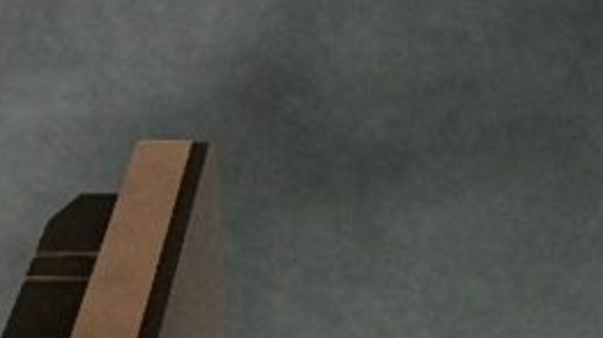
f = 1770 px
Input: How far away from the viewer does the surface at (81, 123) sit in centimeters?
Output: 18.9 centimetres
Input: For the log: distance between the surface at (516, 17) and the surface at (14, 169) in centimeters?
Output: 5.6 centimetres
Input: Find the depth of the surface at (516, 17). I need it in centimeters.
Output: 18.0 centimetres
Input: Is the surface at (215, 125) nearer than 40 centimetres to the camera or not?
Output: yep
Input: Find the depth of the surface at (14, 169). I need it in centimeters.
Output: 19.2 centimetres
Input: Can you tell how far the surface at (468, 74) is from the camera in centimeters?
Output: 18.3 centimetres
